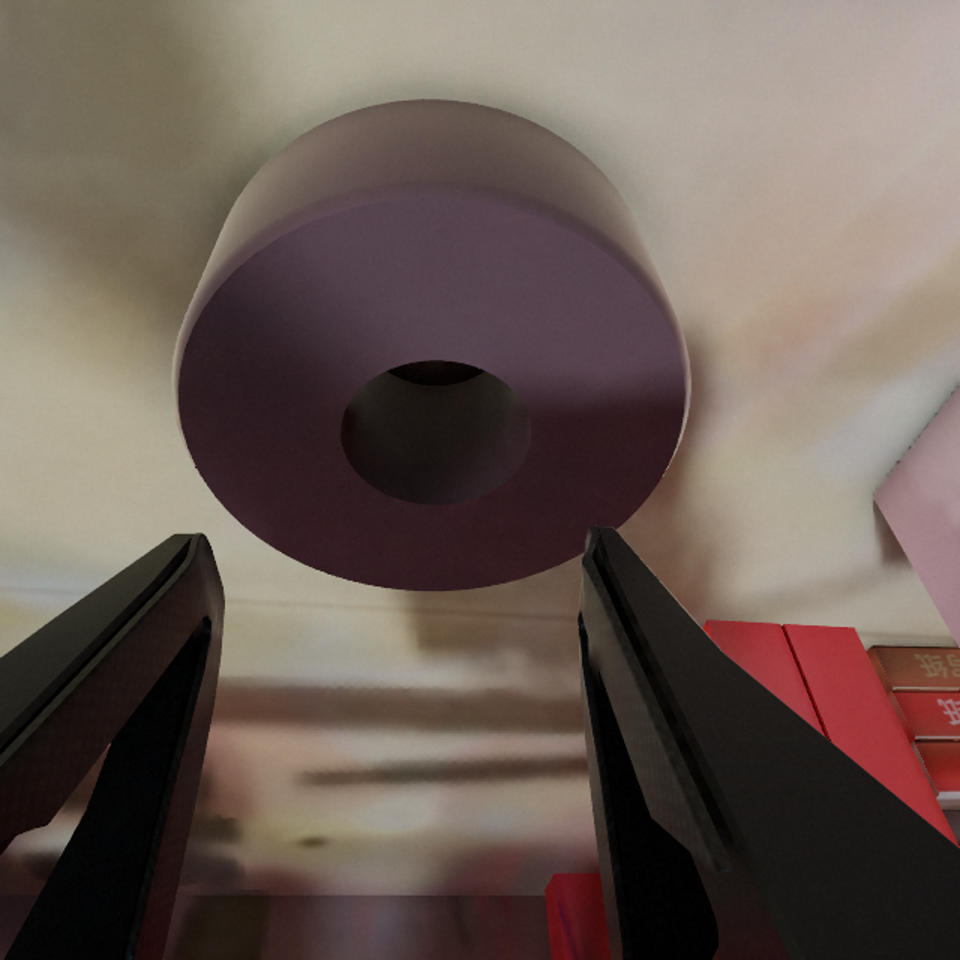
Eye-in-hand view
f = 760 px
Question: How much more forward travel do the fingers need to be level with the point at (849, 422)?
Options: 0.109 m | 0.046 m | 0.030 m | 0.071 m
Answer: 0.109 m

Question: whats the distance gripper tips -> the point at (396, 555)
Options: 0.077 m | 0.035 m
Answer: 0.077 m

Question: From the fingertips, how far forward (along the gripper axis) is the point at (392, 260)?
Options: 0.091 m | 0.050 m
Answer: 0.050 m

